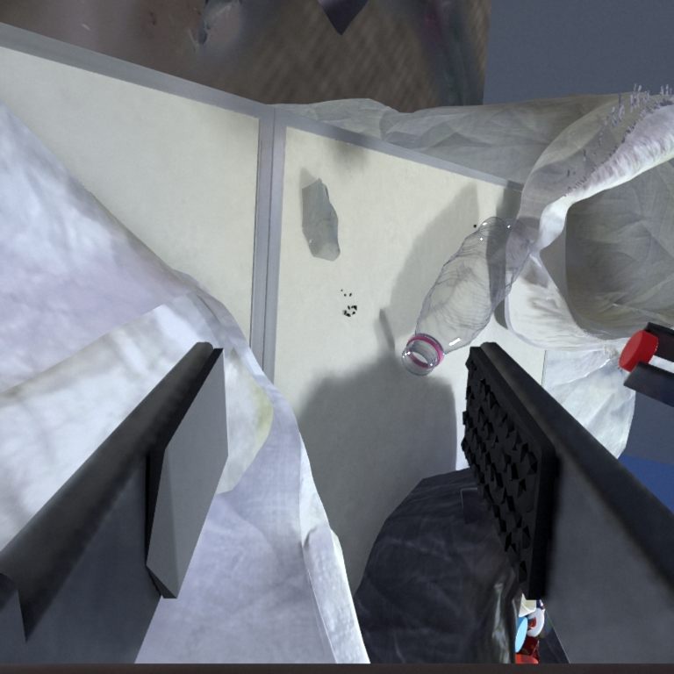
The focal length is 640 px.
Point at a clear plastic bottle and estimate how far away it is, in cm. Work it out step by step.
Pixel: (454, 295)
Edges: (438, 277), (491, 315)
Span in the image = √((491 - 438)² + (315 - 277)²) = 65 px
True span ≈ 5.5 cm
Depth = focal length × true span / span in the image = 640 × 5.5 / 65 = 54.2 cm
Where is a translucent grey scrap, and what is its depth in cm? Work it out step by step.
Pixel: (313, 227)
Edges: (316, 180), (322, 258)
Span in the image = √((322 - 316)² + (258 - 180)²) = 78 px
True span ≈ 4.9 cm
Depth = focal length × true span / span in the image = 640 × 4.9 / 78 = 40.2 cm
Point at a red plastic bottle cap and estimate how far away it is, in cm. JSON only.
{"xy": [643, 344], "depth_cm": 44.1}
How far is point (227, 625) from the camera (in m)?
0.316
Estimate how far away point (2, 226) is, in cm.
22.5
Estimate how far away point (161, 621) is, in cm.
31.7
